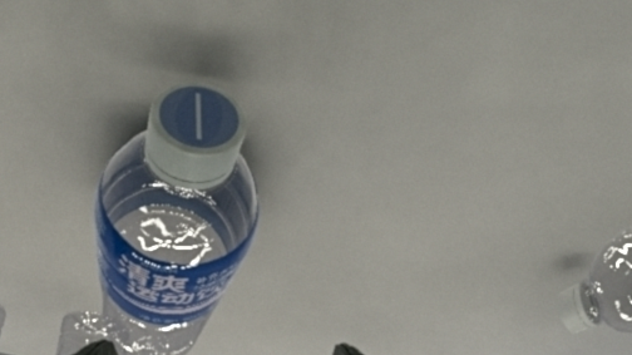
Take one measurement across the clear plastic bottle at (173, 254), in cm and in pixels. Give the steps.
True span ≈ 5.6 cm
Edges: (95, 236), (238, 269)
Span in pixels = √((238 − 95)² + (269 − 236)²) = 147 px
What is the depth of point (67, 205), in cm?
26.4
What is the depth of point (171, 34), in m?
0.163
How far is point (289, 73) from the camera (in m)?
0.175
